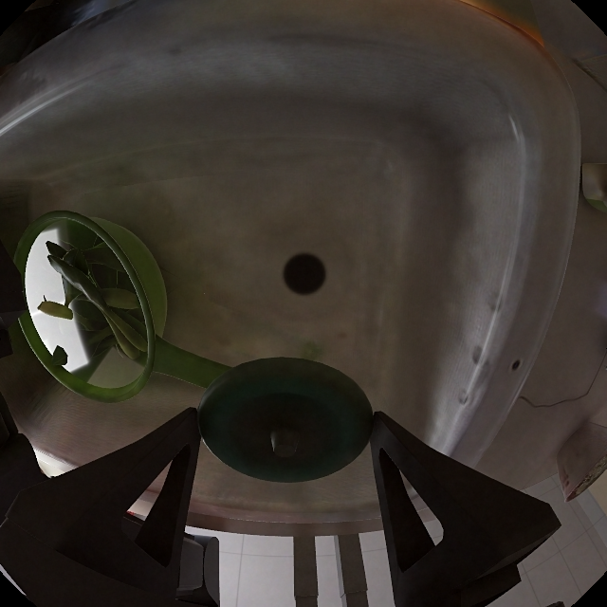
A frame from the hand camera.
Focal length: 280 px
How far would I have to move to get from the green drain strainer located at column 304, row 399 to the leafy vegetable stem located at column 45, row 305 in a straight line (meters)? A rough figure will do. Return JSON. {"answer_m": 0.23}
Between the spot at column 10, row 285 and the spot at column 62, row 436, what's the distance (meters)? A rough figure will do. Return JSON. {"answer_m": 0.24}
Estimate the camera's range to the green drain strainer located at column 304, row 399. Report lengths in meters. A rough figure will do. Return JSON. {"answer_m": 0.09}
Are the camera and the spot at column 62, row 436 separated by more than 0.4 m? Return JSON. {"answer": false}
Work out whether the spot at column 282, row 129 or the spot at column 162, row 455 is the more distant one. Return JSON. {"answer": "spot at column 282, row 129"}
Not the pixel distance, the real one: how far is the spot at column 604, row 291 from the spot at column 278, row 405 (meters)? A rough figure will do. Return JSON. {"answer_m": 0.33}
